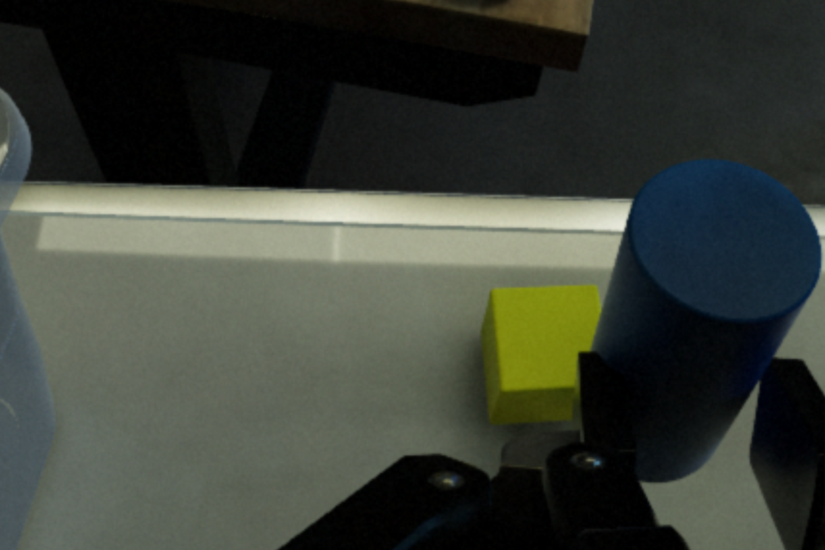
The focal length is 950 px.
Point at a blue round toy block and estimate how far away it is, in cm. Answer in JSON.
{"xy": [681, 325], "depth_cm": 13.4}
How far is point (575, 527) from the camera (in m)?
0.104
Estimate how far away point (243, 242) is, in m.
0.267
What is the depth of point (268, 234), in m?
0.269
